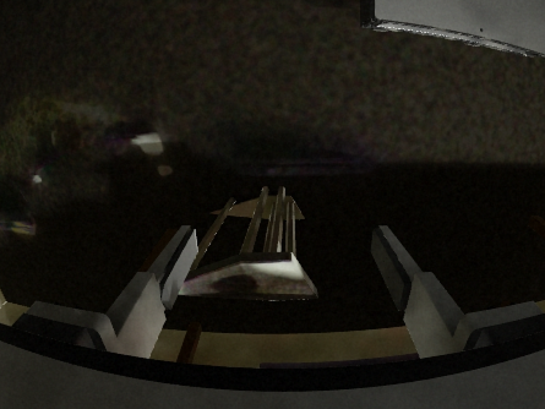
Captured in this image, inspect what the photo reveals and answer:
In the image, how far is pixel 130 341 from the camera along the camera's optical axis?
80mm

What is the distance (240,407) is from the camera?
45 mm

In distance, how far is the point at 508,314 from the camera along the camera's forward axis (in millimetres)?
63

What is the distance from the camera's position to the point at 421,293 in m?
0.092

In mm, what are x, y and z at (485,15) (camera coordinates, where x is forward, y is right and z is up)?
(500, 461, 411)

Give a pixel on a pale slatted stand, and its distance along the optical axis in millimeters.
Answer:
[245,279], 558 millimeters

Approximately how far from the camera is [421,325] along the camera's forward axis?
90 mm

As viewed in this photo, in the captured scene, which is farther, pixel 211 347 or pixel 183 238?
pixel 211 347

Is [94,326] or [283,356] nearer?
[94,326]

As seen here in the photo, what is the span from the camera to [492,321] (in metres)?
0.062

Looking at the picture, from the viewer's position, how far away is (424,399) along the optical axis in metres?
0.043

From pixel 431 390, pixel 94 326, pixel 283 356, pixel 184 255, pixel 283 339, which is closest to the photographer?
pixel 431 390

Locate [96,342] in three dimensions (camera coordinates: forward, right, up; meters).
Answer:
(0.066, -0.044, -0.034)

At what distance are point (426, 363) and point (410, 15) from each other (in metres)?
0.673

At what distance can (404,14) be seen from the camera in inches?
20.60

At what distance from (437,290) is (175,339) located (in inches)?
57.65

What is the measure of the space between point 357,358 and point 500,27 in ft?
4.092

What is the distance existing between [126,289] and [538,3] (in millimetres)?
921
